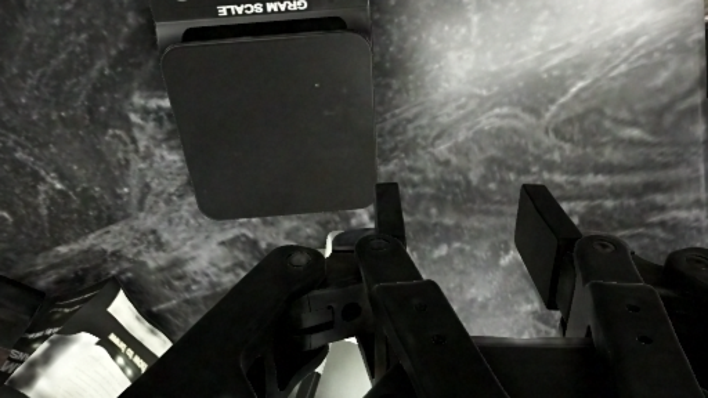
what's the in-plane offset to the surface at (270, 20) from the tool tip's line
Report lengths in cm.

left: 8.7, up: 3.8

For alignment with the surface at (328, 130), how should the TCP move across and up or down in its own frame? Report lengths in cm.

left: 5.3, down: 3.1

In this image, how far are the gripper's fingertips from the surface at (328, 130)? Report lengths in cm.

18.8

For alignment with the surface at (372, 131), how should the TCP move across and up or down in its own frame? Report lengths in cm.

left: 2.4, down: 3.2

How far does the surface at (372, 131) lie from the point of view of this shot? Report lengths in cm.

34.6

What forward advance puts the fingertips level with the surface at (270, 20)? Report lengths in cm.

17.8

